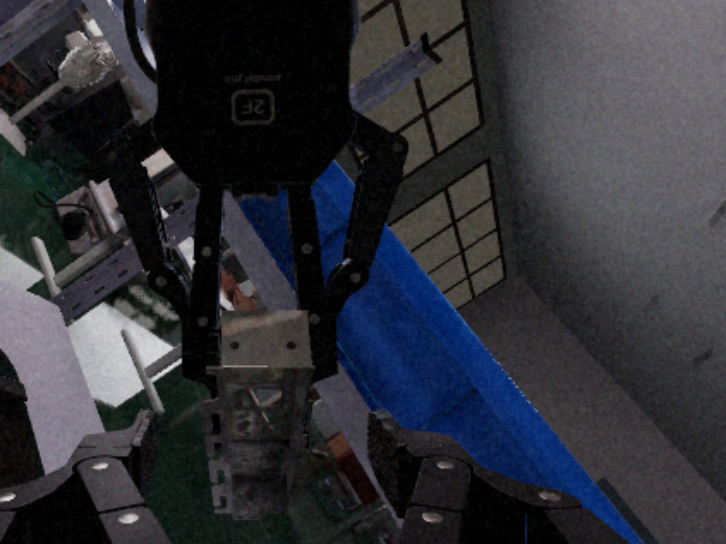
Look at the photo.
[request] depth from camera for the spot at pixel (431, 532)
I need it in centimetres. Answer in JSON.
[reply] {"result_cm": 11.3}
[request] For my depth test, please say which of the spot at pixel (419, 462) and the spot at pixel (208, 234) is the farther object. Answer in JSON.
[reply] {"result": "spot at pixel (208, 234)"}
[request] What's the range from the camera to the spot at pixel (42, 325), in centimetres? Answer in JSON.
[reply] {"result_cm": 84.6}
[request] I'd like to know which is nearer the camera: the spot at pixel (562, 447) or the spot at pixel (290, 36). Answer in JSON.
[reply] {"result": "spot at pixel (290, 36)"}
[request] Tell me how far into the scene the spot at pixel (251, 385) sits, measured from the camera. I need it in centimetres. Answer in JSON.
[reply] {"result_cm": 21.4}
